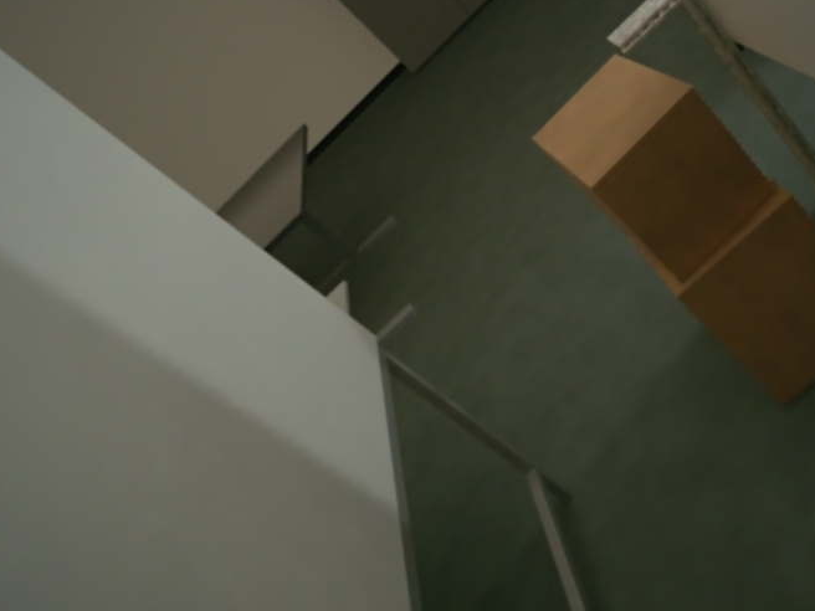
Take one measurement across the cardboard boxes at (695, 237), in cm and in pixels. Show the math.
Real size ≈ 31.9 cm
Edges: (657, 273), (765, 174)
Size in pixels = sqrt((765 - 657)^2 + (273 - 174)^2) = 147 px
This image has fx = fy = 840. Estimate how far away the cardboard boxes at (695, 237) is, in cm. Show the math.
Distance = focal length * real size / size in pixels = 840 * 31.9 / 147 = 182.3 cm
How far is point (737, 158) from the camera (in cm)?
171.0
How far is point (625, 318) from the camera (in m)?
2.620
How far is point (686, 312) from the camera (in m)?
2.441
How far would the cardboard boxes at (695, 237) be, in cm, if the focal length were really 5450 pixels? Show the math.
Distance = focal length * real size / size in pixels = 5450 * 31.9 / 147 = 1182.7 cm
